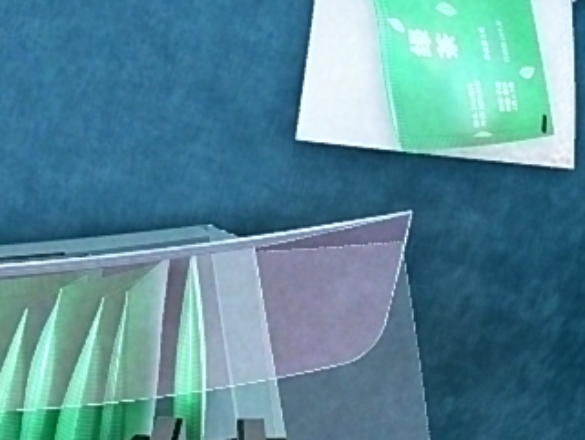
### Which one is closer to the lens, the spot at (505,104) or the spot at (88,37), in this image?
The spot at (88,37).

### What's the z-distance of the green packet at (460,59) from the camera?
10.1 inches.

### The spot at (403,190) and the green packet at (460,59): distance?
2.5 inches.

